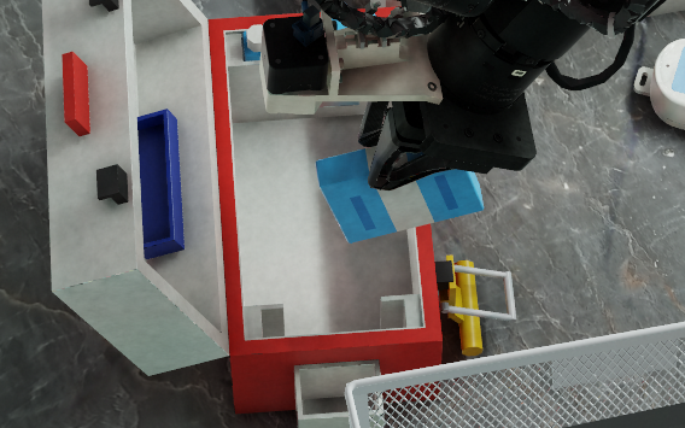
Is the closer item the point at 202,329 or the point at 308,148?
the point at 202,329

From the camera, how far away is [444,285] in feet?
5.907

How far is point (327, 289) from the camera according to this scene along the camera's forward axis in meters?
1.859

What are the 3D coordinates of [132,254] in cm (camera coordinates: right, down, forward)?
(-11.3, 2.2, 166.6)

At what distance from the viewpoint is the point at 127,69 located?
1721 mm

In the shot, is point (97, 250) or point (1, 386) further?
point (1, 386)

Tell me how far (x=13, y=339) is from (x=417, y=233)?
0.254m

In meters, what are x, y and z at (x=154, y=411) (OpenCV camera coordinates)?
(-0.110, 0.116, 1.830)

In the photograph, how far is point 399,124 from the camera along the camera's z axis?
1.622m

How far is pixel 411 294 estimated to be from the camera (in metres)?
1.782

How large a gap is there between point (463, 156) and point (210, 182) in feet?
0.785

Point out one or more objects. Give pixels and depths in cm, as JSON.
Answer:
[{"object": "white wire basket", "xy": [568, 357], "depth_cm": 141.3}, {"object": "white power strip", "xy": [675, 91], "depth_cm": 190.1}]

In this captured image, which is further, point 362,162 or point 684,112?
point 684,112

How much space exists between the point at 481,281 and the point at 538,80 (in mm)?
147

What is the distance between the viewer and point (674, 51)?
191.5cm

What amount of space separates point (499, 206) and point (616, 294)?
0.300 ft

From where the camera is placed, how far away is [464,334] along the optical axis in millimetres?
1830

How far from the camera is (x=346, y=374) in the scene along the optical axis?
1786 mm
